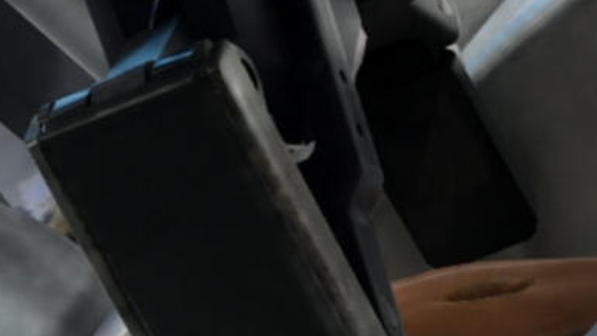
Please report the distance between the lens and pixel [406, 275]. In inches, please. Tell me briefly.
From the lens, pixel [406, 275] is about 32.0 inches away.
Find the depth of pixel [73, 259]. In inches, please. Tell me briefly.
Relative to the camera, pixel [73, 259] sits at a depth of 33.3 inches.
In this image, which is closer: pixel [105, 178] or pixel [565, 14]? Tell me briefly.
Of pixel [105, 178] and pixel [565, 14], the camera is closer to pixel [105, 178].
